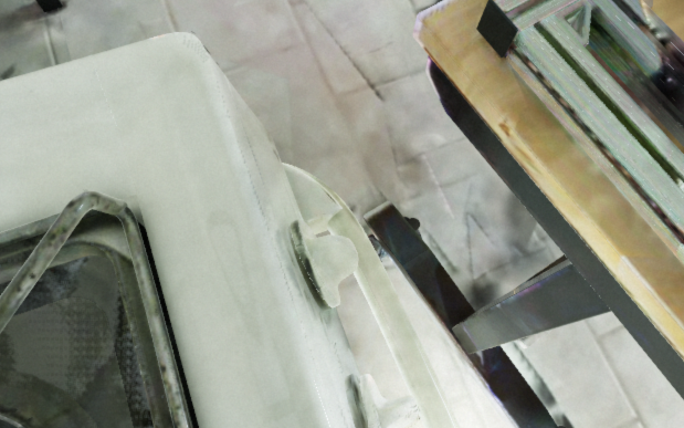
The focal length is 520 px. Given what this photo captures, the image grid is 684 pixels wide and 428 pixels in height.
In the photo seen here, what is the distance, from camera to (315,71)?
132.4 centimetres

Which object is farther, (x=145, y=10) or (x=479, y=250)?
(x=145, y=10)

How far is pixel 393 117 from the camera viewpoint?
1.29 meters

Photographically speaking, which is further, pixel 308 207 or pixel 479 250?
pixel 479 250

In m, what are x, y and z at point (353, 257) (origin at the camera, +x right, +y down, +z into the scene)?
(0.006, 0.024, 0.287)

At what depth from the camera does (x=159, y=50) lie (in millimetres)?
248

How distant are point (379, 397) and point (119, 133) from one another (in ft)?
0.59

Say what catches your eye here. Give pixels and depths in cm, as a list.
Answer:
- burner knob [335,251]: 27.5 cm
- grate [107,204]: 21.3 cm

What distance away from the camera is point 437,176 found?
123.7 centimetres

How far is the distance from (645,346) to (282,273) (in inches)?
15.45

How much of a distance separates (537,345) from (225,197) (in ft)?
3.42

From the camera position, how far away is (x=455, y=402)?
1070 millimetres

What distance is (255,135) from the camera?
30.9 centimetres

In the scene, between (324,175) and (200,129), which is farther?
(324,175)

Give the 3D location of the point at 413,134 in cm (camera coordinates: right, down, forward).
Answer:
(17.5, -19.4, 127.3)

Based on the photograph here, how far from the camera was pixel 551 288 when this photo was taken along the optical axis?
1.850 ft

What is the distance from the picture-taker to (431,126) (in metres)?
1.28

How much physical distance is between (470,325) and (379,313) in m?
0.56
